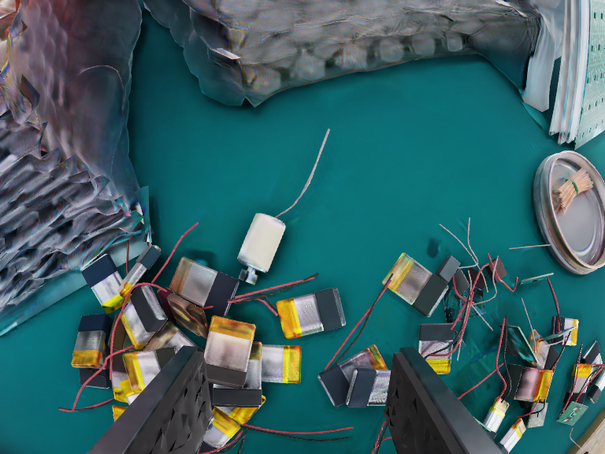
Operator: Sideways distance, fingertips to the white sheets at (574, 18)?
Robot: 183 mm to the right.
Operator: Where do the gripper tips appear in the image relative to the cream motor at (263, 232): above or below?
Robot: Below.
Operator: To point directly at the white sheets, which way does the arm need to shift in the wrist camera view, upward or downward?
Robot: Up.
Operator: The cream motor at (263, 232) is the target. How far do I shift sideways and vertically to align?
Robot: 17 mm to the left, 34 mm up.
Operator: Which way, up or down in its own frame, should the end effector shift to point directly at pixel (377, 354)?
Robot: Down.
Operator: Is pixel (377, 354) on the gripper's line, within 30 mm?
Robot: No.
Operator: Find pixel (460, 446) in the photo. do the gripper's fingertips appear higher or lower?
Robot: Higher.
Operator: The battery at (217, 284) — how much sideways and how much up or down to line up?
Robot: 40 mm to the left, 8 mm up.
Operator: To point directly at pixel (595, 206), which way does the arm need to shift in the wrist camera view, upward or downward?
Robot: Up.
